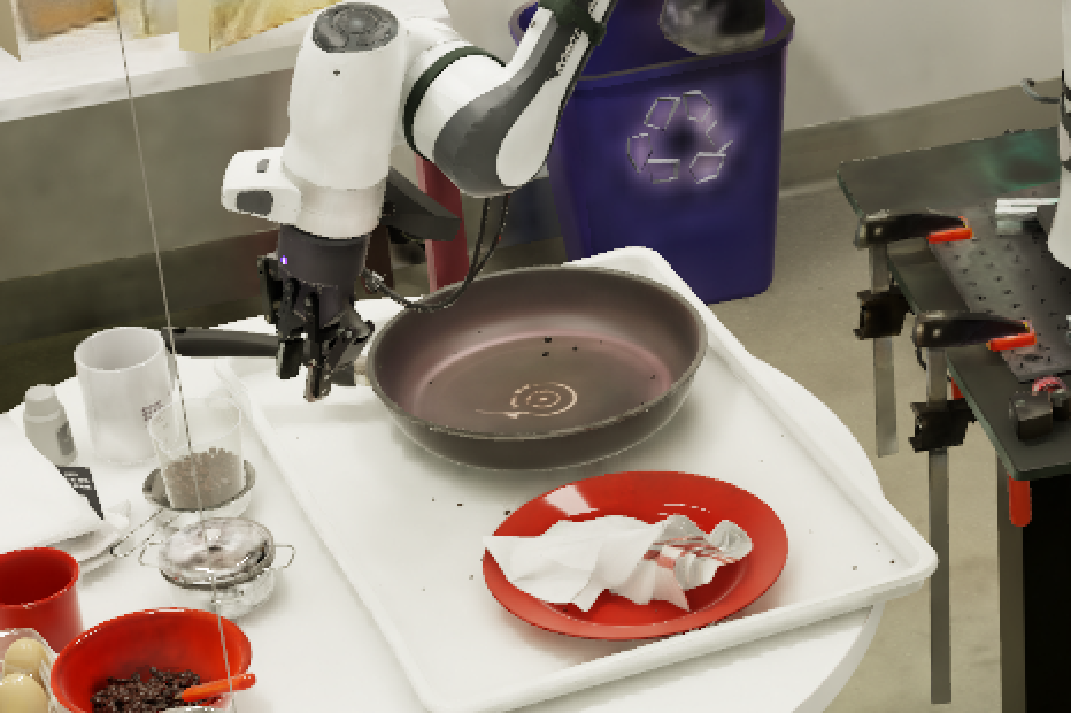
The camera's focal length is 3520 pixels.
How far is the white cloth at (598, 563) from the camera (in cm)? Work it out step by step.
Physical size ≈ 20.3 cm
Endpoints: (497, 563), (732, 563)
Size in the image = 732 - 497 = 235 px
Distance from the camera = focal length · physical size / size in the image = 3520 · 20.3 / 235 = 304.1 cm
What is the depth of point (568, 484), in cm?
305.2
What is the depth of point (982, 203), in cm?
326.9
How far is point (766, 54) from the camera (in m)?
4.577
